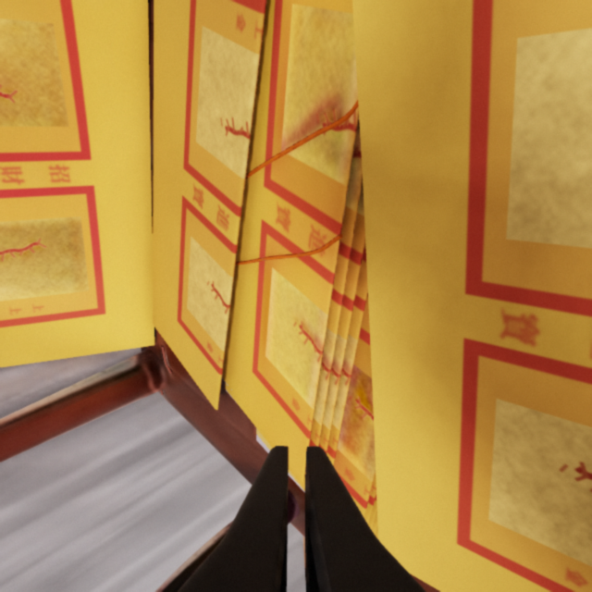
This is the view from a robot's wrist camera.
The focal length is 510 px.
**camera to the thin orange strand near (248,262) distance pls**
32.7 cm.

**Depth of the point at (117,544) from the viewer?**
66.8 cm.

**The yellow sheet near (187,236) — depth?**
37.4 cm.

**Which one is closer to the lens, the point at (464,432) or the point at (87,33), in this image?**
The point at (464,432).

**Please identify which of the point at (236,145) and the point at (146,119) is nearest the camera.**
The point at (236,145).

